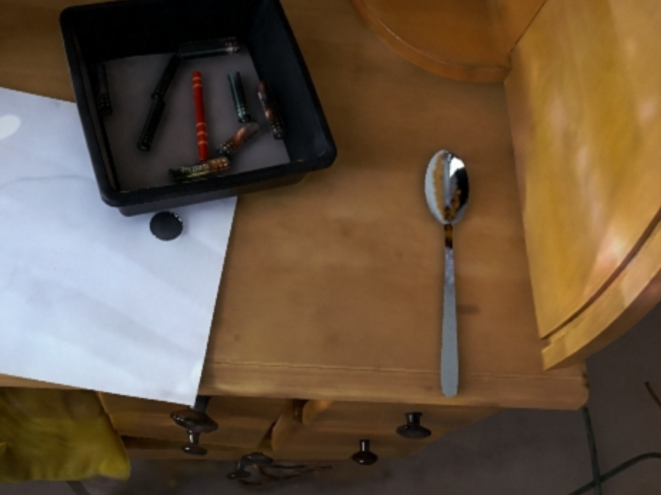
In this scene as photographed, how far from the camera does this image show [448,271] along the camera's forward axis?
54.4 cm

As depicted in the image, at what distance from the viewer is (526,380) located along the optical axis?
533mm

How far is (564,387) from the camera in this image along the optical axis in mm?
538

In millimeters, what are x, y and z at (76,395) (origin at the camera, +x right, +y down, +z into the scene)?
(-276, 161, 747)

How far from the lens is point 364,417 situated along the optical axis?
24.77 inches

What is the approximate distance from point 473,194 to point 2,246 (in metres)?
0.368

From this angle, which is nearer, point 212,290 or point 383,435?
point 212,290

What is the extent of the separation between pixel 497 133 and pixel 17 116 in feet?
1.301

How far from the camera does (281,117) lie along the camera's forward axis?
566 mm

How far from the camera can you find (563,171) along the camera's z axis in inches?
20.95

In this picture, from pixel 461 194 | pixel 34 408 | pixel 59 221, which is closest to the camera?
pixel 59 221

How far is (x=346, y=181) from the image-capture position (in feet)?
1.863

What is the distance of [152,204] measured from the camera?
49.6cm

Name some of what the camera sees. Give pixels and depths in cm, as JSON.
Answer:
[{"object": "black tray", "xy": [139, 66], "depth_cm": 56.3}, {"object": "battery", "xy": [206, 49], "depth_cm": 57.0}, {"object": "black disc", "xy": [167, 223], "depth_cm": 51.5}, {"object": "spoon", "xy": [448, 180], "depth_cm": 58.1}]

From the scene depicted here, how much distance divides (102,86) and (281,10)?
15.4cm

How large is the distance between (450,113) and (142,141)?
0.267 m

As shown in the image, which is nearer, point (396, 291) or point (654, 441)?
point (396, 291)

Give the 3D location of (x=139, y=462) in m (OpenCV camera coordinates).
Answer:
(-0.323, 0.364, 1.167)
